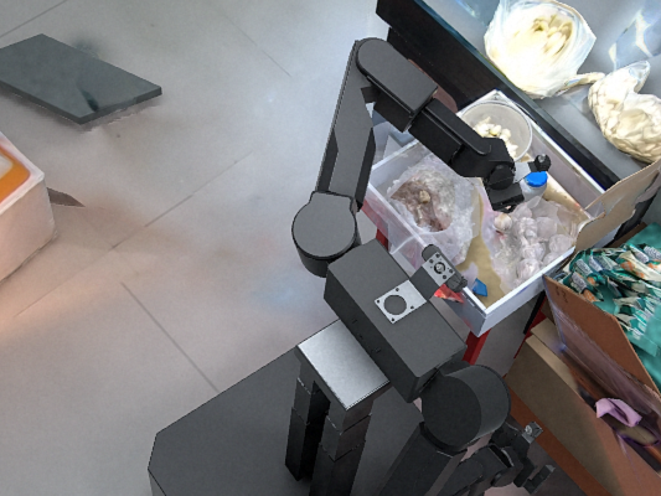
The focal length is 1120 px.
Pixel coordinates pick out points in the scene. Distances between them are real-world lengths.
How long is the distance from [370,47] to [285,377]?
89.8 cm

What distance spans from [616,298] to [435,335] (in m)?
0.553

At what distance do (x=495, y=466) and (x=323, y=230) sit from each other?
0.620 m

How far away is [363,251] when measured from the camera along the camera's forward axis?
199.8cm

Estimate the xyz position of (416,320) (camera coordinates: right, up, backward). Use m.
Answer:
(0.148, -0.125, -1.936)

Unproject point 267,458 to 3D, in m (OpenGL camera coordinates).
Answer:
(-0.146, -0.484, -2.578)

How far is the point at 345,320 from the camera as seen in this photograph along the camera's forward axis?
2.035 metres

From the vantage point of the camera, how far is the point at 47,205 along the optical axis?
9.798 feet

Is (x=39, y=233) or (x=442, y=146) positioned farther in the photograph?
(x=39, y=233)

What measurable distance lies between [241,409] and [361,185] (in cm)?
78.8

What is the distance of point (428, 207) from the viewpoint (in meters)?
2.362

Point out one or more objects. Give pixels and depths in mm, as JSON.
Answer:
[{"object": "dark grey slab", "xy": [87, 94], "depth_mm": 3267}, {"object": "packet", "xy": [641, 258], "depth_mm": 2281}, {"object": "white box", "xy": [0, 257], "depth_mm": 2946}, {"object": "cardboard box", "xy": [584, 326], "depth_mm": 2262}]

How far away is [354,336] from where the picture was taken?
203.9 cm

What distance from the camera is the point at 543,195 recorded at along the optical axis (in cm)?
249.7

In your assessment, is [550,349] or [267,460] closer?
[550,349]

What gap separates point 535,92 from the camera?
2.496m

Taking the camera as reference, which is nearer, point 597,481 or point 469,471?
point 469,471

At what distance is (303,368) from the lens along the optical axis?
2.093 meters
